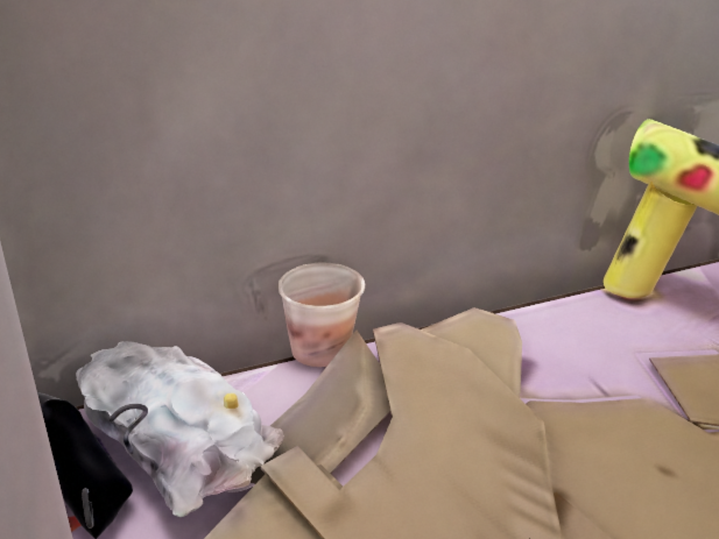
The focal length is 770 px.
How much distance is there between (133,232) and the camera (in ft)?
2.013

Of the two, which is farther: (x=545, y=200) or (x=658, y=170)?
(x=545, y=200)

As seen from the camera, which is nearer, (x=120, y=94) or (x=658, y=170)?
(x=120, y=94)

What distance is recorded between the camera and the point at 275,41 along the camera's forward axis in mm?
594

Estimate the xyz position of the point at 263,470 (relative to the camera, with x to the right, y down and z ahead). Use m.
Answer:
(-0.061, 0.129, 0.494)

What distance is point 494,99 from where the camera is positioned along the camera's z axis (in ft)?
2.285

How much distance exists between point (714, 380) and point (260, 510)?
1.314ft

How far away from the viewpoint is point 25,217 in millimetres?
563

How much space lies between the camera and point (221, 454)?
504 millimetres

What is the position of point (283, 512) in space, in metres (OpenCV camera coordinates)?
(-0.047, 0.151, 0.479)

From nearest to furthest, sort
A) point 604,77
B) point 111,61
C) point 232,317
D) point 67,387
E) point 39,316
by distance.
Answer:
1. point 111,61
2. point 39,316
3. point 67,387
4. point 232,317
5. point 604,77

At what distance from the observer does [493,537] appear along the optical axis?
47.1 centimetres

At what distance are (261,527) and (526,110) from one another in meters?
0.448

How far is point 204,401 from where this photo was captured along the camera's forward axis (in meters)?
0.521

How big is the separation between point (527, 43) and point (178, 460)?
458mm

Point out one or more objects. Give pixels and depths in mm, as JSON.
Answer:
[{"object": "spotted yellow tube animal", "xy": [695, 182], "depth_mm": 683}, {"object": "cup", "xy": [314, 318], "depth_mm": 624}]

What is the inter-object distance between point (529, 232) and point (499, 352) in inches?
6.88

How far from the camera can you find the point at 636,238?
2.429 ft
